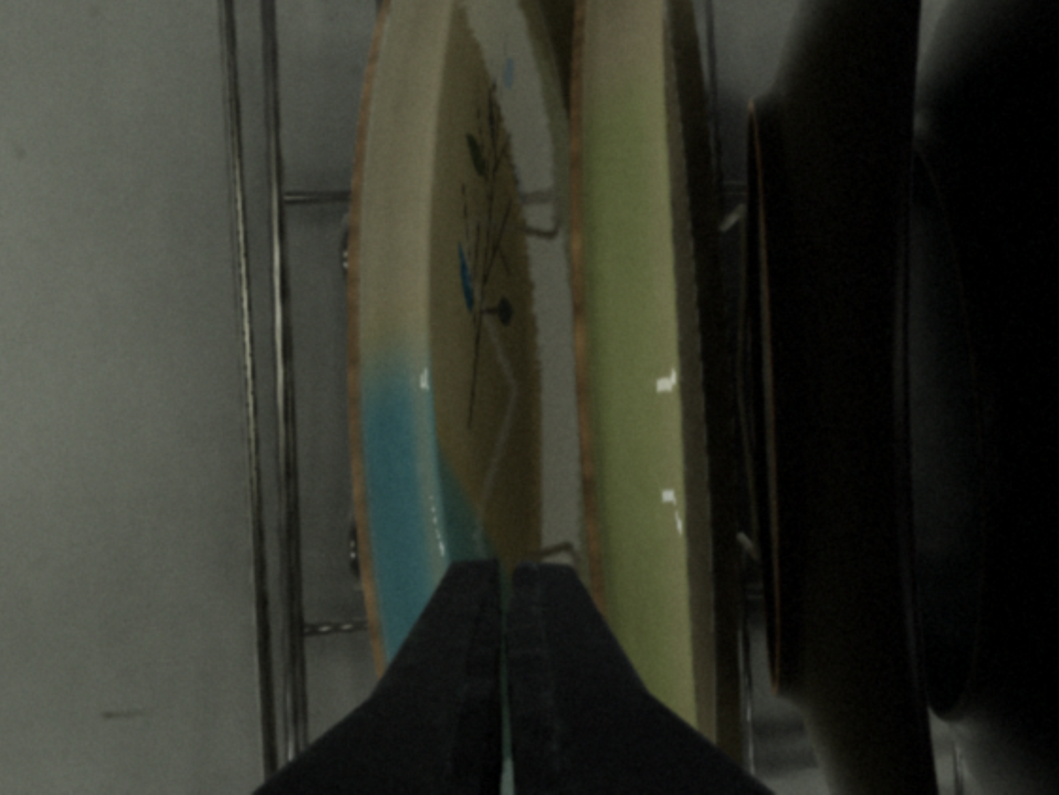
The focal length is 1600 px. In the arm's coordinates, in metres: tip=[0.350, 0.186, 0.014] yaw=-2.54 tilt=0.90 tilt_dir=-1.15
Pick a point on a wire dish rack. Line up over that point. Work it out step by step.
Wire dish rack: pixel (272, 118)
Where the gripper would land: (380, 498)
Offset right in the picture: about -0.007 m
Offset up in the picture: about 0.083 m
Picture right, in the arm's axes = (cos(yaw), sin(yaw)) = (cos(-2.54), sin(-2.54)) = (-0.824, -0.566)
Picture up, in the arm's axes = (-sin(yaw), cos(yaw)) = (0.566, -0.824)
Move = offset right * picture right + offset up * picture up = -0.007 * (-0.824, -0.566) + 0.083 * (0.566, -0.824) = (0.053, -0.064) m
Target = tip + move = (0.350, 0.186) + (0.053, -0.064) = (0.403, 0.122) m
Distance to move = sqrt(0.053^2 + (-0.064)^2) = 0.083 m
Lined up before the move (within 0.02 m)? 0.083 >= 0.02, so no
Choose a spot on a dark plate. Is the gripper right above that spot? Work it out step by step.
Dark plate: pixel (831, 148)
Where the gripper would land: (380, 498)
Offset right in the picture: about 0.079 m
Offset up in the picture: about 0.057 m
Picture right, in the arm's axes = (cos(yaw), sin(yaw)) = (cos(-2.54), sin(-2.54)) = (-0.824, -0.566)
Picture up, in the arm's axes = (-sin(yaw), cos(yaw)) = (0.566, -0.824)
Move = offset right * picture right + offset up * picture up = 0.079 * (-0.824, -0.566) + 0.057 * (0.566, -0.824) = (-0.033, -0.092) m
Target = tip + move = (0.350, 0.186) + (-0.033, -0.092) = (0.317, 0.094) m
Distance to move = sqrt((-0.033)^2 + (-0.092)^2) = 0.098 m
Lined up (within 0.02 m)? 0.098 >= 0.02, so no
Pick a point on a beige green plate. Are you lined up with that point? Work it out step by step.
Beige green plate: pixel (652, 272)
Where the gripper would land: (380, 498)
Offset right in the picture: about 0.038 m
Offset up in the picture: about 0.033 m
Picture right, in the arm's axes = (cos(yaw), sin(yaw)) = (cos(-2.54), sin(-2.54)) = (-0.824, -0.566)
Picture up, in the arm's axes = (-sin(yaw), cos(yaw)) = (0.566, -0.824)
Move = offset right * picture right + offset up * picture up = 0.038 * (-0.824, -0.566) + 0.033 * (0.566, -0.824) = (-0.013, -0.049) m
Target = tip + move = (0.350, 0.186) + (-0.013, -0.049) = (0.337, 0.137) m
Distance to move = sqrt((-0.013)^2 + (-0.049)^2) = 0.051 m
Lined up (within 0.02 m)? 0.051 >= 0.02, so no
